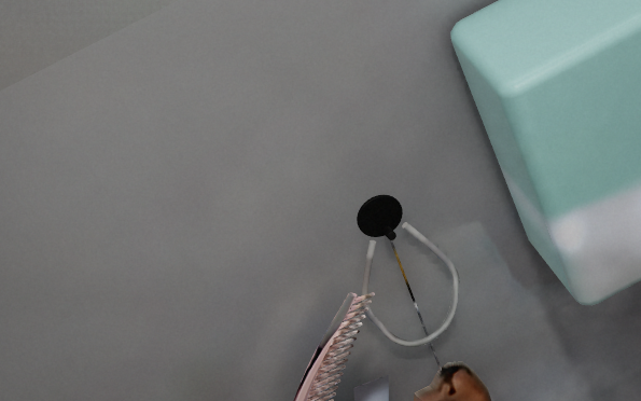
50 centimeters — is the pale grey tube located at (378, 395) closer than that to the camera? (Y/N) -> N
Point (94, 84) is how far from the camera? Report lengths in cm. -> Roughly 103.2 centimeters from the viewpoint.
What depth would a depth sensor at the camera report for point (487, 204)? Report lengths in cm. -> It's about 116.9 centimeters away.
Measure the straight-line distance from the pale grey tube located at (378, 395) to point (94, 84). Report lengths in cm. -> Around 31.1 centimeters.
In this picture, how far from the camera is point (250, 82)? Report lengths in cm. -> Point (250, 82) sits about 106.4 centimeters away.
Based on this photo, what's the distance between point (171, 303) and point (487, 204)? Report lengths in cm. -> I'd say 22.5 centimeters.
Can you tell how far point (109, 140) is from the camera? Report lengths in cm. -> Around 105.4 centimeters.
